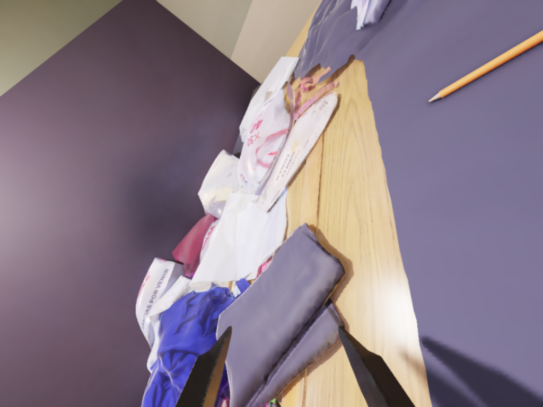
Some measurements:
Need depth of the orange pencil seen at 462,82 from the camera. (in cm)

I'd estimate 19.2 cm.

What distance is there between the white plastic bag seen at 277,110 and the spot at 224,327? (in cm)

Best guess: 64.5 cm.

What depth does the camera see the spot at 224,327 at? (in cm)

35.9 cm.

